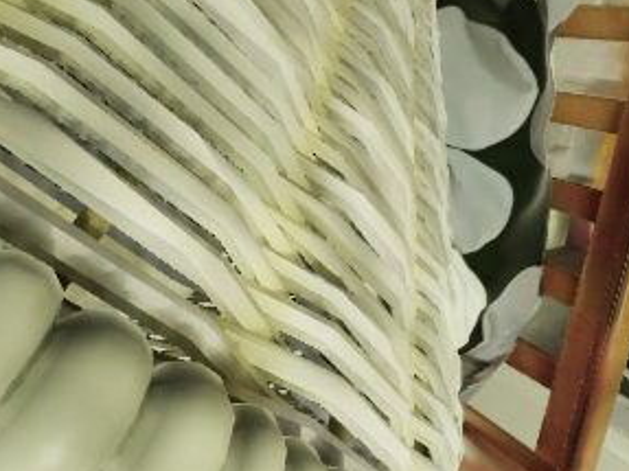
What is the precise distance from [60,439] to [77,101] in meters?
0.03

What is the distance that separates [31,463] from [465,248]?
0.53m

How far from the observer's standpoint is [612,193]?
22.20 inches

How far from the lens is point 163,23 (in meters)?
0.06

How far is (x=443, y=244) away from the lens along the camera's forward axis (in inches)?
4.74

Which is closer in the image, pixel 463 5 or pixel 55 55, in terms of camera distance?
pixel 55 55

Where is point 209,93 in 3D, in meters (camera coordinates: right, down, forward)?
(-0.010, -0.015, 0.064)

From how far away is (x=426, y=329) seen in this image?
0.291 feet

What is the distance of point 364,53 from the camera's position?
103mm

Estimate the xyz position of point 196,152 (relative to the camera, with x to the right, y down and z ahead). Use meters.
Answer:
(-0.010, -0.008, 0.056)

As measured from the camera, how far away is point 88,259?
4.3cm

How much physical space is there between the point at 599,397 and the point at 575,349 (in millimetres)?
57

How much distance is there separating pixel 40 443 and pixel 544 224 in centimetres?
61.1

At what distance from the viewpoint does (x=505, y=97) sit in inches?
17.91

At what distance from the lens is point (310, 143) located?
77mm

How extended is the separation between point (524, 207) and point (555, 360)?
0.22 m

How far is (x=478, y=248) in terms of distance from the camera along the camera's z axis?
0.54 m

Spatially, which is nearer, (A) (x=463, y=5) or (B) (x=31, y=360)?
(B) (x=31, y=360)

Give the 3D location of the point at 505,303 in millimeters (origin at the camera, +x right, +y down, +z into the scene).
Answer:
(206, 73, 597)

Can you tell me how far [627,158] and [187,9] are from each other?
0.59m
